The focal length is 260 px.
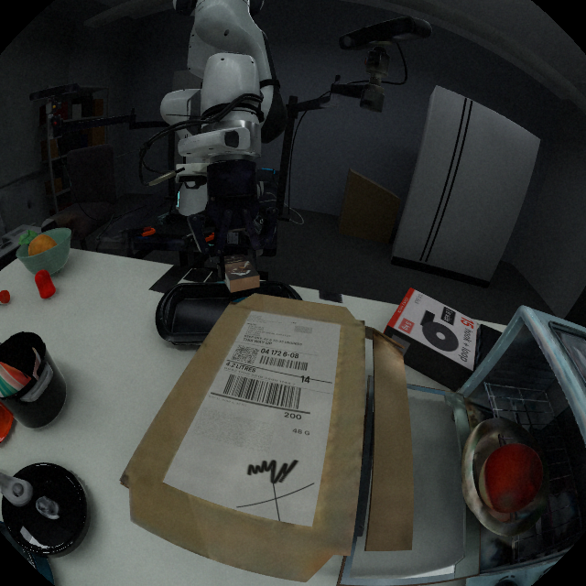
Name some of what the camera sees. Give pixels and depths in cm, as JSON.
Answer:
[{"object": "small brown box", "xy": [241, 269], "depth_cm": 38.9}, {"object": "red toy fruit", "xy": [514, 479], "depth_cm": 13.5}, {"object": "black pot lid", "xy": [80, 493], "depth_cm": 14.8}, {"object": "brown cardboard box", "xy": [255, 445], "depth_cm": 16.1}]

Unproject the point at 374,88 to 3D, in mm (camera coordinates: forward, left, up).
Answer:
(285, -118, 299)

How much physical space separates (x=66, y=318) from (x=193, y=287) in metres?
0.27

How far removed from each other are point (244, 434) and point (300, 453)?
43 mm

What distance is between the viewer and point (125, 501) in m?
0.17

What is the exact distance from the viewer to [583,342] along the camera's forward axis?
17.2cm

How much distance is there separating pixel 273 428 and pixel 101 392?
0.898 ft

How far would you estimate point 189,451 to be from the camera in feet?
0.49

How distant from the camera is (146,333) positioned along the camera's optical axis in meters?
0.38

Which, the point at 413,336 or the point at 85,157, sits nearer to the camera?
the point at 413,336

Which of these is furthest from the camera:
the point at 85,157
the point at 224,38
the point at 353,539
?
the point at 85,157

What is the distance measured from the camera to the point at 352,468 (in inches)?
5.82

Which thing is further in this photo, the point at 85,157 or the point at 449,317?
the point at 85,157

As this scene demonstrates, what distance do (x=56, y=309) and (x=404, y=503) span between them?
0.63 metres

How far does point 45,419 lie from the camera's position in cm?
19.5

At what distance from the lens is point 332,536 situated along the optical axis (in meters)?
0.11

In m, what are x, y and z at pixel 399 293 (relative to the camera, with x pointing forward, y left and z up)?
(2.087, -0.907, -0.004)

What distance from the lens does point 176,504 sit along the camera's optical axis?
0.381ft
